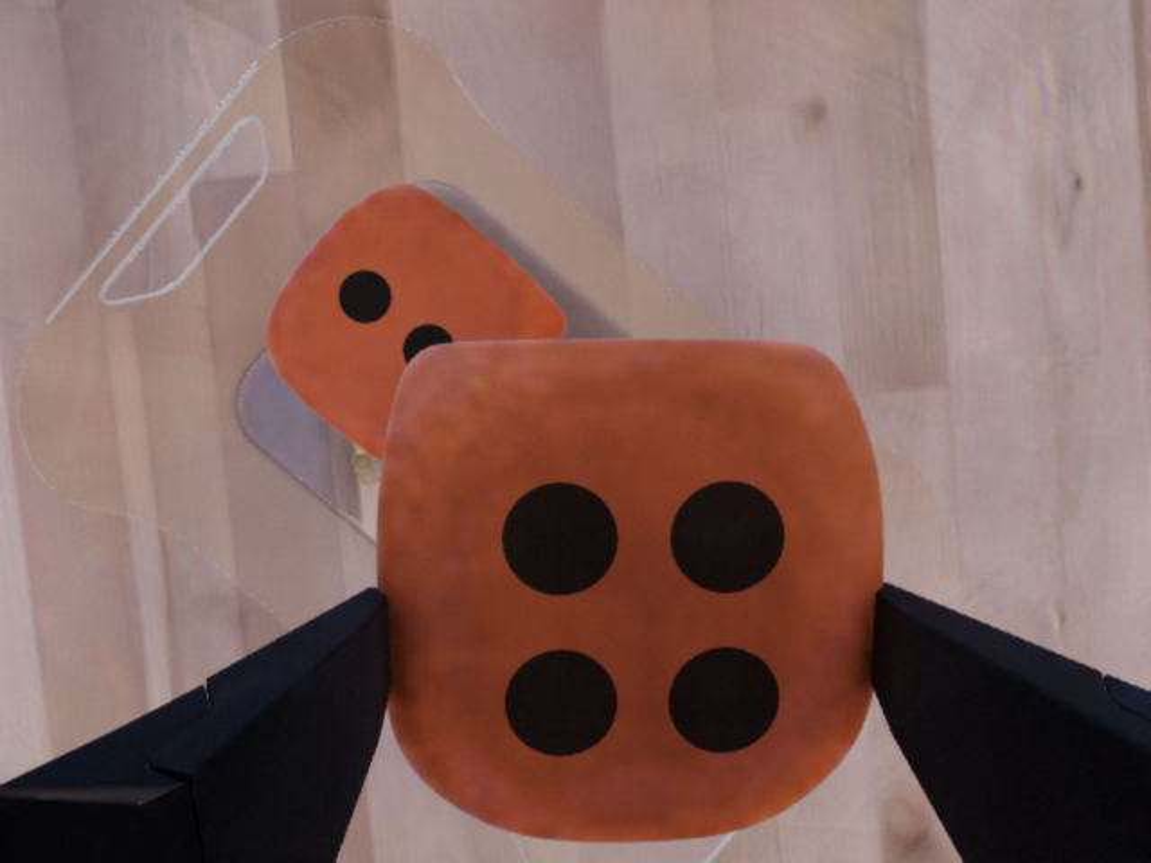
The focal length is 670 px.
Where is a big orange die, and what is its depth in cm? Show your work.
Pixel: (585, 569)
Endpoints: (630, 338), (630, 843)
Size in pixels = 843 - 338 = 505 px
Physical size ≈ 7.8 cm
Depth = focal length × physical size / size in pixels = 670 × 7.8 / 505 = 10.3 cm
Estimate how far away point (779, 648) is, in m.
0.102
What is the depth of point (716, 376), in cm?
9.8
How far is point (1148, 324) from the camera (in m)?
0.306
